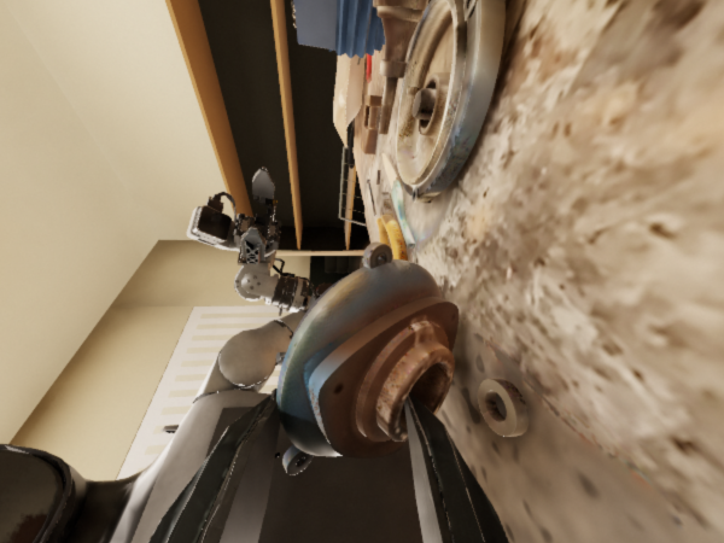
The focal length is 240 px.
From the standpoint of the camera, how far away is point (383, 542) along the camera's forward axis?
0.660 feet

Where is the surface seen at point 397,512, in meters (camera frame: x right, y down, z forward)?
(0.030, 0.224, 0.218)

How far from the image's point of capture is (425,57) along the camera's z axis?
6.91 inches

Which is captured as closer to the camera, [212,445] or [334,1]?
[212,445]

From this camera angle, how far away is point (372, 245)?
0.096 metres

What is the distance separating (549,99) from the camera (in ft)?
0.298

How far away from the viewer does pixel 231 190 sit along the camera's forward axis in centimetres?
164.8

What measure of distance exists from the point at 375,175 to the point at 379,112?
8.9 centimetres

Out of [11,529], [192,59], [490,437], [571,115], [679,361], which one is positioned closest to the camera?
[679,361]

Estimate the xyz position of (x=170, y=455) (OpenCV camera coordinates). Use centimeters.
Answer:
(-17.8, 16.9, 20.9)

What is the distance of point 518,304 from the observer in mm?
104

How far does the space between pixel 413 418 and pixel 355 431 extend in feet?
0.092

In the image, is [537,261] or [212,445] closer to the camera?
[537,261]

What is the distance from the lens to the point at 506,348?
0.361 ft

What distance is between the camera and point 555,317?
0.087 meters

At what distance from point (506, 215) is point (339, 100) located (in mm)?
494

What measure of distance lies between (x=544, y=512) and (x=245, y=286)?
41.3 cm
